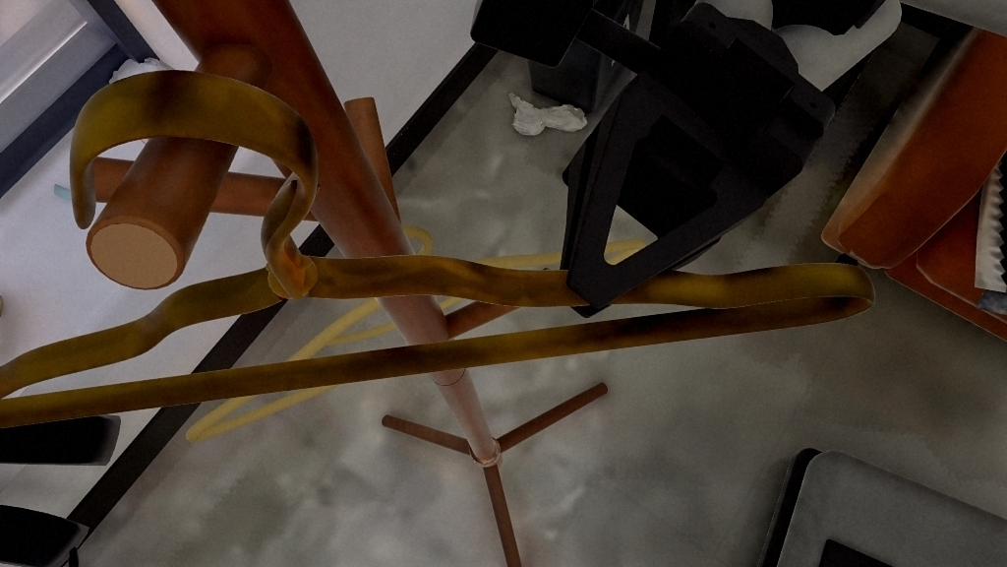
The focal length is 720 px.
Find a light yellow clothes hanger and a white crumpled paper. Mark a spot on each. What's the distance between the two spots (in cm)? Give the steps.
Light yellow clothes hanger: pixel (193, 435), depth ≈ 55.5 cm
White crumpled paper: pixel (563, 113), depth ≈ 150.1 cm
Difference in the image plane ≈ 59.7 cm
Depth difference = 150.1 − 55.5 = 94.6 cm
Distance = √(difference in the image plane² + depth difference²) = √(59.7² + 94.6²) = 111.9 cm
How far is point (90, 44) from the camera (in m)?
1.102
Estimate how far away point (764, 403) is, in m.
1.285
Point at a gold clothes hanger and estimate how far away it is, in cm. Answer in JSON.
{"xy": [178, 91], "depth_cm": 13.6}
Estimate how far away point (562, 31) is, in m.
0.297
